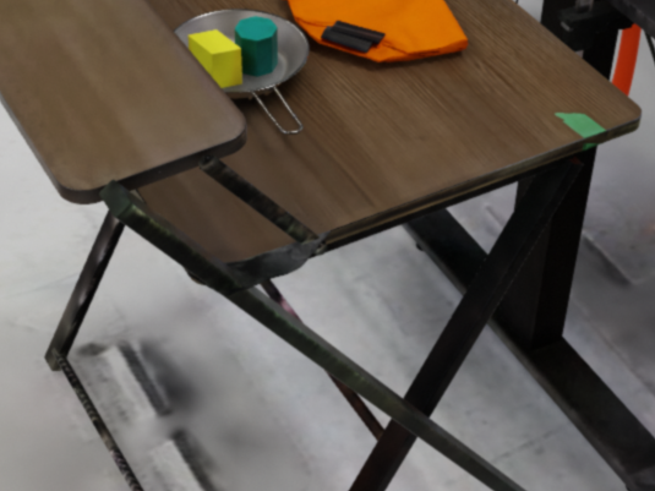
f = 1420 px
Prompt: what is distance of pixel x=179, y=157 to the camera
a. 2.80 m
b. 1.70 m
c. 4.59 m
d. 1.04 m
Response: d

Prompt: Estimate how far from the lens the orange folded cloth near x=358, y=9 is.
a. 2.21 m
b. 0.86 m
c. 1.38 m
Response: c

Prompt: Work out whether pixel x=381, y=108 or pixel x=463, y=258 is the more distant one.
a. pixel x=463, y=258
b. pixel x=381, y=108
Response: a

